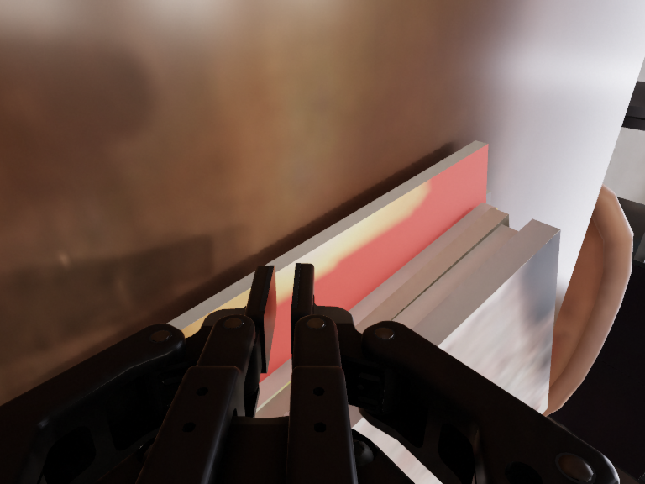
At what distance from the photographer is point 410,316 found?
220 mm

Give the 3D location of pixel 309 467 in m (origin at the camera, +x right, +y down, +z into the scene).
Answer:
(-0.002, 0.038, 0.067)

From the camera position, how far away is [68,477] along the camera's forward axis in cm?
8.9

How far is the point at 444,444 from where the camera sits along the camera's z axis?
0.313ft

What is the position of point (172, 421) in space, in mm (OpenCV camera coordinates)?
(-28, 34, 75)

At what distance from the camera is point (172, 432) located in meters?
0.073

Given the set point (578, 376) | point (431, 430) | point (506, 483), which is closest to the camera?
point (506, 483)

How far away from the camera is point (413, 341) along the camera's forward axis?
0.103 m

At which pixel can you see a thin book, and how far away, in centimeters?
(462,242), 24.4 centimeters

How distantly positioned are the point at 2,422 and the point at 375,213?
173mm

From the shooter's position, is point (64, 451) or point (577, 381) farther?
point (577, 381)

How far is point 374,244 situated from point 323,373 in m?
0.143

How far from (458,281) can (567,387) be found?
0.515 meters

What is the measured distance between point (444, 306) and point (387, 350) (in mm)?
127

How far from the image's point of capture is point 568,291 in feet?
1.883

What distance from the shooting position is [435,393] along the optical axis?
0.091 m

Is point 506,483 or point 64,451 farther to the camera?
point 64,451

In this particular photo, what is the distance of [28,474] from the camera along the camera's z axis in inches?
2.86
